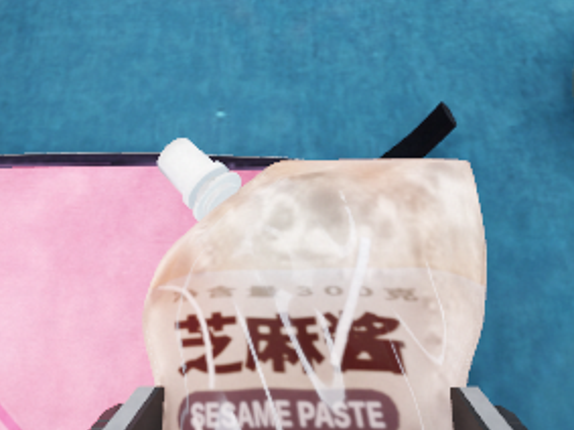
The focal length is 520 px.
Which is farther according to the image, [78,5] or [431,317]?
[78,5]

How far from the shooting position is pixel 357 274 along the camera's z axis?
14.7cm

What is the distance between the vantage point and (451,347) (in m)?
0.143

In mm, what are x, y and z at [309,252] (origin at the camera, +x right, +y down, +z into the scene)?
(6, 12, 151)

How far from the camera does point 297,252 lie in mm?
152

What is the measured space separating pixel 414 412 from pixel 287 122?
168mm

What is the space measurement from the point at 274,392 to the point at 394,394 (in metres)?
0.031

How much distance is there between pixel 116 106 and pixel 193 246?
0.469 ft

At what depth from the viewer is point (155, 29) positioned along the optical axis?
293 millimetres

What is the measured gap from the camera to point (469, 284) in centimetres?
15.4

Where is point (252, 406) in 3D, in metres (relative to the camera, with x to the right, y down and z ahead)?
(-0.009, 0.051, 0.131)

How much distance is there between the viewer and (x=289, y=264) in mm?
150

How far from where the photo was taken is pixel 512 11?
0.945 ft

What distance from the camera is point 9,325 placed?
0.708ft

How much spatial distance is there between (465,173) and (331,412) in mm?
93

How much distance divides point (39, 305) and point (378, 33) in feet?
0.698

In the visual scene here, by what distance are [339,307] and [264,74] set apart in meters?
0.168

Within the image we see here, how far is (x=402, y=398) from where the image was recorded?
5.13 inches

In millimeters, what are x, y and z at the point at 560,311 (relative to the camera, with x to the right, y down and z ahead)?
(116, 42, 216)
